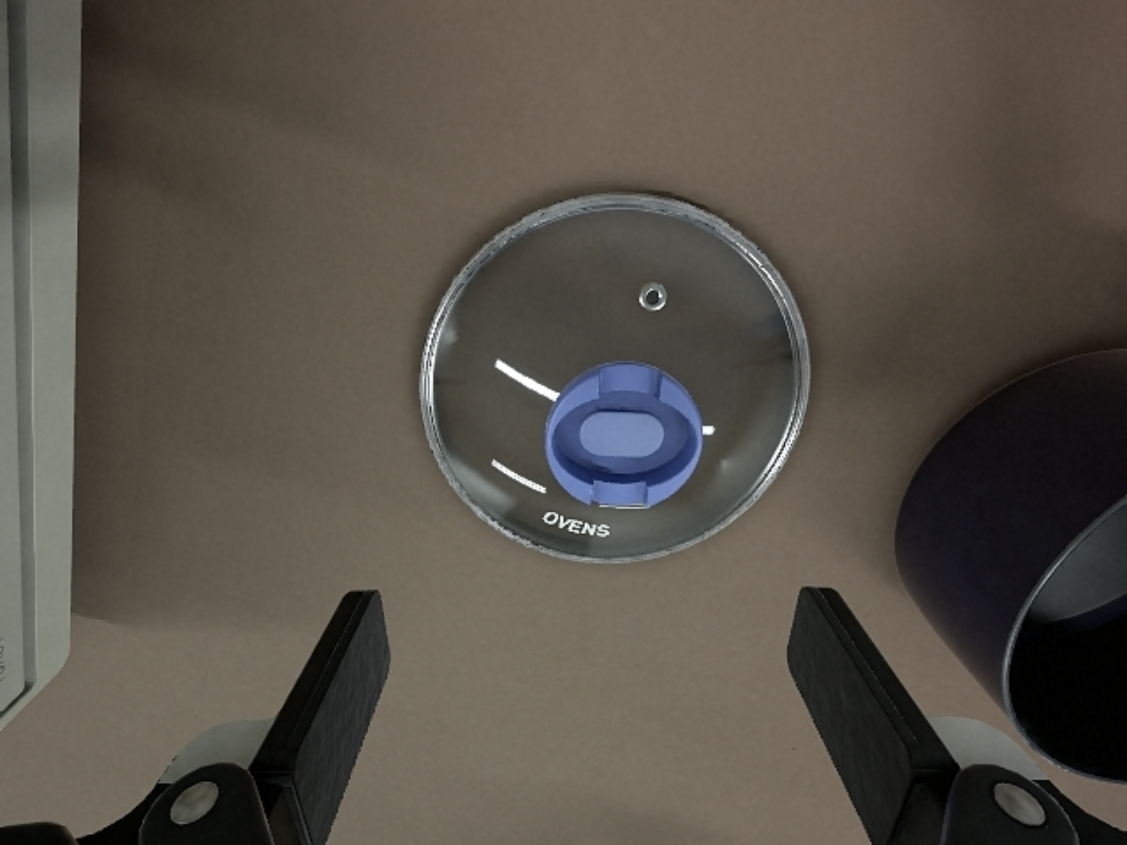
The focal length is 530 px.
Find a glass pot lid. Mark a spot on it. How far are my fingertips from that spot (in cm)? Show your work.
Where the fingertips would meet: pixel (586, 581), depth: about 12.2 cm
Glass pot lid: pixel (615, 428), depth: about 20.5 cm
Forward = object depth - fingertip depth = 20.5 - 12.2 = 8.3 cm
Right of the fingertips: about 1.5 cm
Down from the fingertips: about -3.4 cm
Total distance = sqrt(forward^2 + right^2 + down^2) = sqrt(8.3^2 + 1.5^2 + (-3.4)^2) = 9.1 cm
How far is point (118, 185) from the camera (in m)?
0.209
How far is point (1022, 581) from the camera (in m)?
0.188
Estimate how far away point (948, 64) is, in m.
0.194
